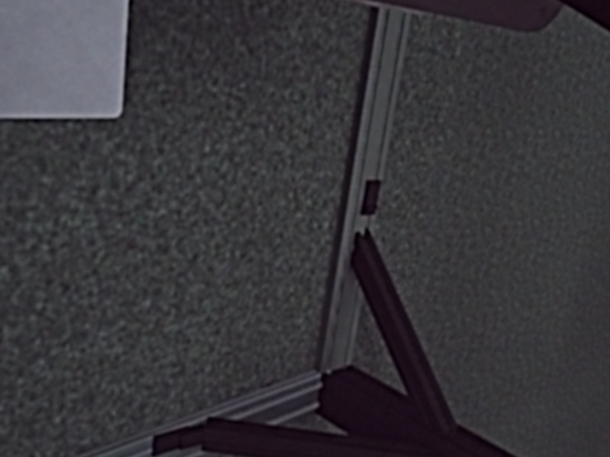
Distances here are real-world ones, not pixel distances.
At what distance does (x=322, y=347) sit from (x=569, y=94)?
2.811 ft

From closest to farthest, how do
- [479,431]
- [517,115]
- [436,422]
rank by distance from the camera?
[436,422], [517,115], [479,431]

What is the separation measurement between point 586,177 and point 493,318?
1.493 feet

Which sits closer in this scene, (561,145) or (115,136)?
(115,136)

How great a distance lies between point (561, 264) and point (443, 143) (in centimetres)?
71.2

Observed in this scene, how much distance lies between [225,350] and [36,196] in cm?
41.2

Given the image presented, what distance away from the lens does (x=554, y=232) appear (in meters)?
1.887

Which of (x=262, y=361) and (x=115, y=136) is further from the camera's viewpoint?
(x=262, y=361)

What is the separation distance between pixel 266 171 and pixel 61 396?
0.421m

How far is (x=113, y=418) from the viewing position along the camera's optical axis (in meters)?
1.097

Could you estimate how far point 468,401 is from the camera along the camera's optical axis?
6.015ft

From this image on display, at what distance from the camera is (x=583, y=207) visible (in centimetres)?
196.1

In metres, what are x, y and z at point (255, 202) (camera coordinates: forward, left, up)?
(1.159, 0.074, 0.039)

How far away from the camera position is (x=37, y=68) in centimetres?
20.5

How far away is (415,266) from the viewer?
1503 millimetres

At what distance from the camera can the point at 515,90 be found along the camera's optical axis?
1565 millimetres

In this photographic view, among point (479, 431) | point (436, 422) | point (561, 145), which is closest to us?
point (436, 422)

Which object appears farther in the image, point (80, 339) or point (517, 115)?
point (517, 115)

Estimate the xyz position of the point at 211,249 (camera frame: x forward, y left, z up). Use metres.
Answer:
(1.129, 0.134, -0.030)

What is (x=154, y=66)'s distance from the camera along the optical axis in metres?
0.977

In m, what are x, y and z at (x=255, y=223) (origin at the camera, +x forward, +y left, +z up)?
(1.172, 0.074, 0.008)

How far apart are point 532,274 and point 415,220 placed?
0.558 meters

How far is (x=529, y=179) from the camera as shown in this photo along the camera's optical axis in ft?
5.633
